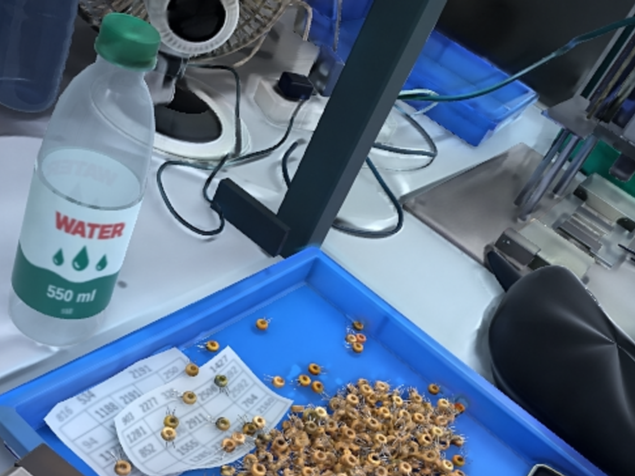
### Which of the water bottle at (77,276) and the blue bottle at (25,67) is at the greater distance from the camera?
the blue bottle

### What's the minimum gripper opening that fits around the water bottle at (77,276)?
6 centimetres or so.

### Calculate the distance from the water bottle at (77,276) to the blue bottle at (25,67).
They're about 31 centimetres apart.

